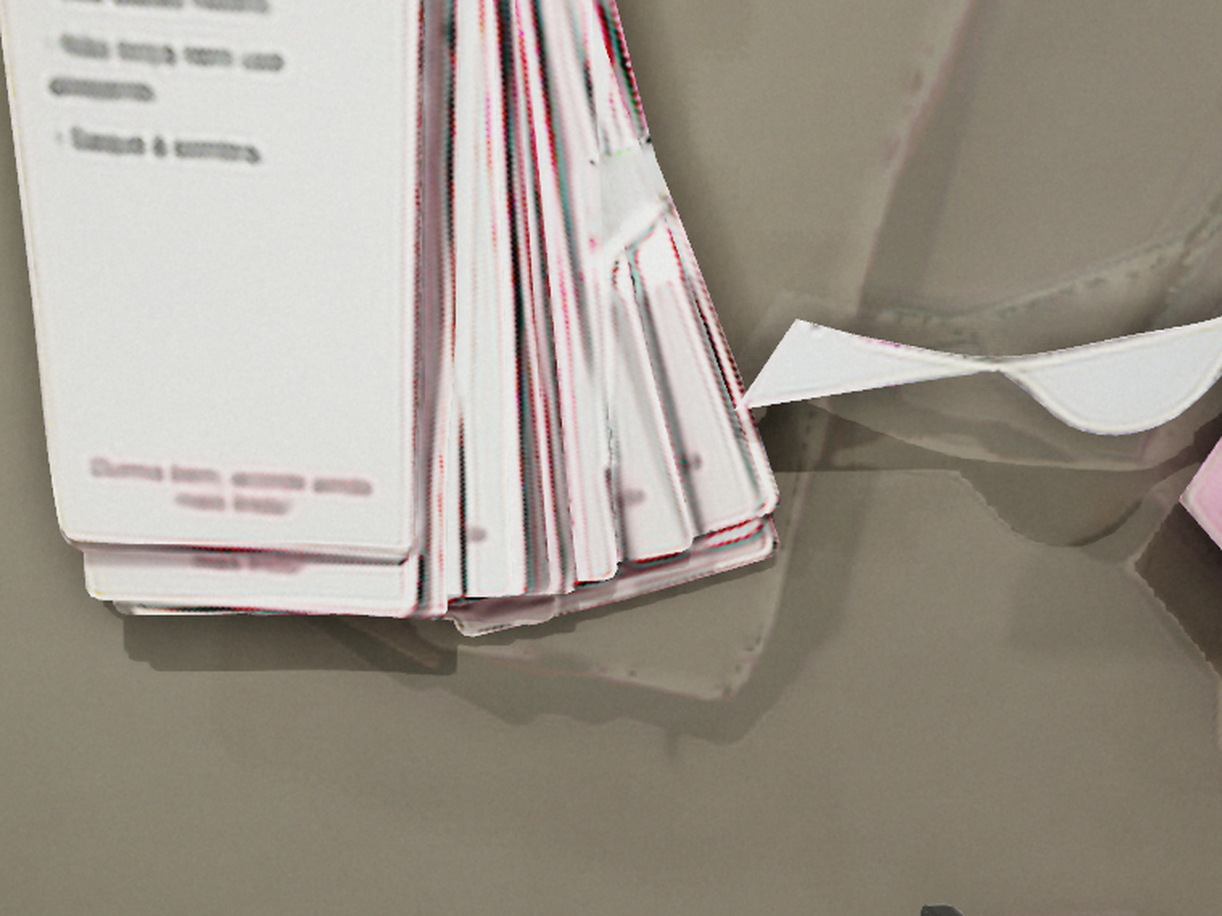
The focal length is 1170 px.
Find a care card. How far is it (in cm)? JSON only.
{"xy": [185, 406], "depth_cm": 13.4}
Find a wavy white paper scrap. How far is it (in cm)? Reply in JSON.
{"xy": [1108, 387], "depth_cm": 13.0}
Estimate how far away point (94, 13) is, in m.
0.118
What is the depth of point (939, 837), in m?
0.168
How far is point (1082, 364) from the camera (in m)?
0.129
